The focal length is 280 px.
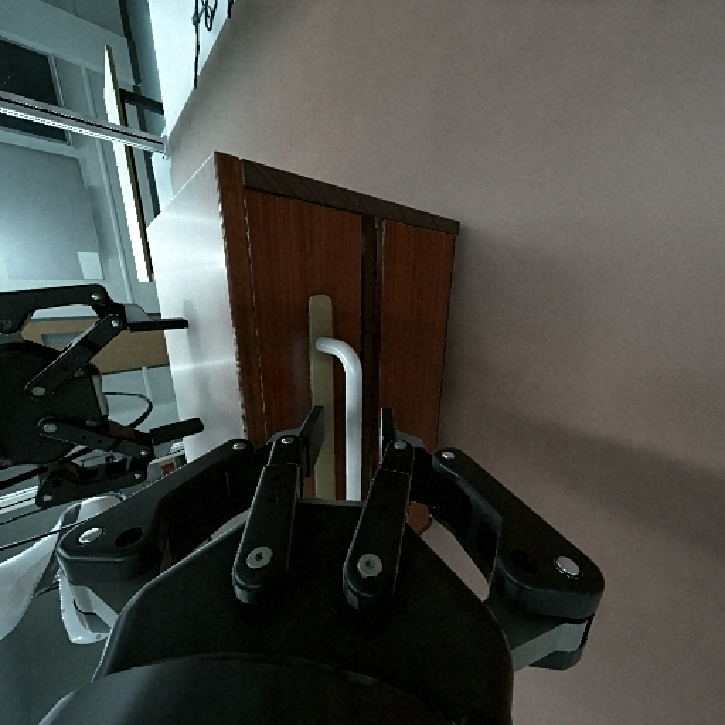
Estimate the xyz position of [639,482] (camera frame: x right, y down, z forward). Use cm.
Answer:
(19.3, 8.4, 19.8)

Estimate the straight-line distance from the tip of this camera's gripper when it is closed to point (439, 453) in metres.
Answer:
0.07

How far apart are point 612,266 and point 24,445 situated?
1.310 feet

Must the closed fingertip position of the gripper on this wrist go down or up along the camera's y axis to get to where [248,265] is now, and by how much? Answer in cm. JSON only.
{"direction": "up", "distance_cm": 8.4}

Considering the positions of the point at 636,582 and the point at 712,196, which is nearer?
the point at 712,196

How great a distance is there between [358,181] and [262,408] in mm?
312

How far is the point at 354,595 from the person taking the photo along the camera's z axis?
5.9 cm

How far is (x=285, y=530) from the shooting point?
0.07 meters

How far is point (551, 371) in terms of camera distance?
22.7 cm

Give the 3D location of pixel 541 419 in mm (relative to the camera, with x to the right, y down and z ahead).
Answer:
(151, 48, 238)

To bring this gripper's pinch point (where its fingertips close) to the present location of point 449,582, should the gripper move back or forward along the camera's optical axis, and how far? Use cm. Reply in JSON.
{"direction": "back", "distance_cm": 9.9}

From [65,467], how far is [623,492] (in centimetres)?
40.0

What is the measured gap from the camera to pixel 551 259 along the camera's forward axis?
21.4 centimetres

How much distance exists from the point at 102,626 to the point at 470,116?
0.36m

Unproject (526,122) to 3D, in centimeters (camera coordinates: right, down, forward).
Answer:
(12.2, -18.0, 21.2)

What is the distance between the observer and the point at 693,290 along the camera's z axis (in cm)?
16.5

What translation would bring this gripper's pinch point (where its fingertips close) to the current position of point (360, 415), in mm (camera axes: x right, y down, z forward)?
(4, -2, 6)

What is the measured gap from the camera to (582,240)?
199mm

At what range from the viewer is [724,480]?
169 mm

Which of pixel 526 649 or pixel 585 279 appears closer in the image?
pixel 526 649

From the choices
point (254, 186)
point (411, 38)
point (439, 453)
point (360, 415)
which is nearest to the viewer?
point (439, 453)

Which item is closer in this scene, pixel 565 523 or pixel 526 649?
pixel 526 649

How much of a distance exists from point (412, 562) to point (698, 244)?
9.13 inches

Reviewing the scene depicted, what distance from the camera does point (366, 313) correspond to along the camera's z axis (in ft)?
0.70

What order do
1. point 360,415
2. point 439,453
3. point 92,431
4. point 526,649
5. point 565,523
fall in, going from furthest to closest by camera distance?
point 565,523
point 92,431
point 360,415
point 439,453
point 526,649

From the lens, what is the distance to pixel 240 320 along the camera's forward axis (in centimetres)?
14.8
